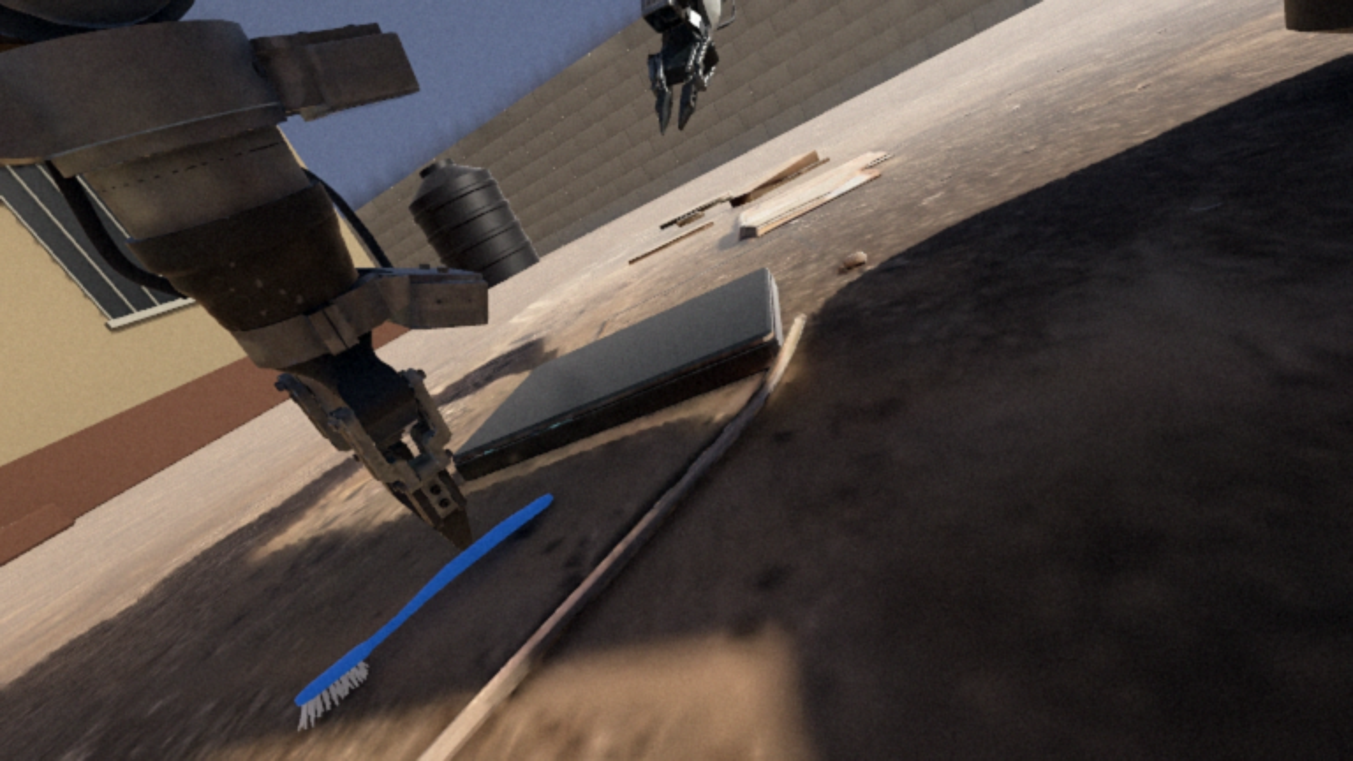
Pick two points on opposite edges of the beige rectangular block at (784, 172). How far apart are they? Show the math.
Real size ≈ 28.2 cm
Opposite edges: (731, 205), (817, 152)
Size in the image = √((817 - 731)² + (205 - 152)²) = 101 px
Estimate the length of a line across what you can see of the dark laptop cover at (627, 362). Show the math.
Real size ≈ 30.8 cm
Opposite edges: (479, 426), (771, 301)
Size in the image = √((771 - 479)² + (426 - 301)²) = 318 px
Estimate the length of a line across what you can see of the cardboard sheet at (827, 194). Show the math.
Real size ≈ 24.1 cm
Opposite edges: (757, 231), (878, 169)
Size in the image = √((878 - 757)² + (231 - 169)²) = 136 px
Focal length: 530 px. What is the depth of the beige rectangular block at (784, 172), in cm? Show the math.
Distance from the camera = focal length · real size / size in the image = 530 · 28.2 / 101 = 148.0 cm
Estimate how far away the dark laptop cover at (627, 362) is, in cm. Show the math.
Distance from the camera = focal length · real size / size in the image = 530 · 30.8 / 318 = 51.3 cm
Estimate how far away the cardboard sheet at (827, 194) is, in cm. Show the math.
Distance from the camera = focal length · real size / size in the image = 530 · 24.1 / 136 = 93.9 cm
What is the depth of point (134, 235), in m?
0.19
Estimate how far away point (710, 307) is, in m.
0.53
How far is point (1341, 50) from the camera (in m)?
0.43
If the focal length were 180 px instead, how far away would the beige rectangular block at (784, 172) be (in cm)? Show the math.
Distance from the camera = focal length · real size / size in the image = 180 · 28.2 / 101 = 50.3 cm
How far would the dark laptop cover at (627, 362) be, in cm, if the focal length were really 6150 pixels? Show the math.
Distance from the camera = focal length · real size / size in the image = 6150 · 30.8 / 318 = 595.7 cm
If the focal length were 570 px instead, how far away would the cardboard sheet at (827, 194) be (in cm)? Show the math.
Distance from the camera = focal length · real size / size in the image = 570 · 24.1 / 136 = 101.0 cm
